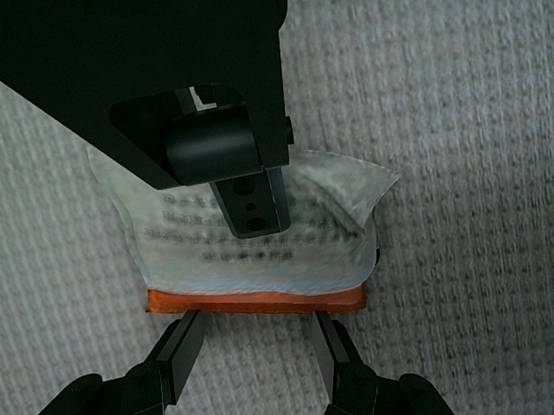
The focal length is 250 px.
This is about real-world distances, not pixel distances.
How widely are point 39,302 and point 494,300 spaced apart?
263 mm

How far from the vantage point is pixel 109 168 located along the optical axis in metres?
0.098

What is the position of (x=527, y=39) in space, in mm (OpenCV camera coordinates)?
(126, -85, 126)

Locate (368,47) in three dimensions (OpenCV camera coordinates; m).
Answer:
(0.046, -0.082, 0.128)

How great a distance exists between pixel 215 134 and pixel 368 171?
0.073 m

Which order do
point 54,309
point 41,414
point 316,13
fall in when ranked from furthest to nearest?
point 54,309 → point 316,13 → point 41,414

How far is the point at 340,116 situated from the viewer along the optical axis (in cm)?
13.2

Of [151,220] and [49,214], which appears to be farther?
[49,214]

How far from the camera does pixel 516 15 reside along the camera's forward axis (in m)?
0.125

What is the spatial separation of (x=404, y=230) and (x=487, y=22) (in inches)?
4.40

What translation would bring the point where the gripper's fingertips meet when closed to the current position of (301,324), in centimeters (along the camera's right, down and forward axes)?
(2.5, 0.4, 0.8)

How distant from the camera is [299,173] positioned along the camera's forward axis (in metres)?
0.094

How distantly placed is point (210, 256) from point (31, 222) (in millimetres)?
115

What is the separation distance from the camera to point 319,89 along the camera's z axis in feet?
0.428

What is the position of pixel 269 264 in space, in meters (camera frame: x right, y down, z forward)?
(-0.003, 0.024, 0.108)

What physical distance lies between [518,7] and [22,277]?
0.302 meters

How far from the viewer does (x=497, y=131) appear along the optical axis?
13.2 centimetres

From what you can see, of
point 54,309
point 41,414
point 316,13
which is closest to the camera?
point 41,414

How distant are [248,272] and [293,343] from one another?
2.62 inches

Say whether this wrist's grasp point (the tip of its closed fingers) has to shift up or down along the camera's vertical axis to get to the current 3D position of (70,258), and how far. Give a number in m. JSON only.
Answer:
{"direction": "up", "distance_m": 0.035}

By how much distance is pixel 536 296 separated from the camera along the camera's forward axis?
142 millimetres

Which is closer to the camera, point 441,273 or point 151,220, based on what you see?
point 151,220

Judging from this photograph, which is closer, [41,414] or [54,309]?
[41,414]

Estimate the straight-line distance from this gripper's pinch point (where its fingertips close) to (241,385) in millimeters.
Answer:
46

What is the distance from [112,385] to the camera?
0.095m

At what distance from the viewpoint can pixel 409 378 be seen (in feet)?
0.301

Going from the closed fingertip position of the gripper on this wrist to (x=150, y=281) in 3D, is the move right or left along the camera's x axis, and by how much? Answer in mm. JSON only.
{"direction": "left", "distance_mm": 57}
